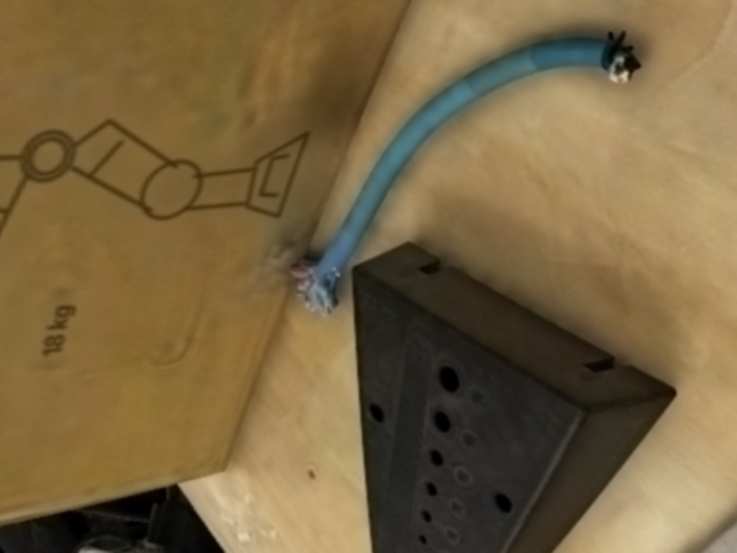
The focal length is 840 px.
1. In three-dimensional space, how far apart are point (102, 169) and the black wedge block at (477, 418)?
about 18.5 cm
2. In three-dimensional space, how far apart are the blue cord at (443, 102) and point (391, 356)?
about 11.5 cm
3. In three-dimensional space, how far apart are point (505, 5) and point (191, 45)?
about 13.9 cm
4. In three-dimensional space, how far apart are point (667, 231) and point (578, 11)?
about 9.9 cm
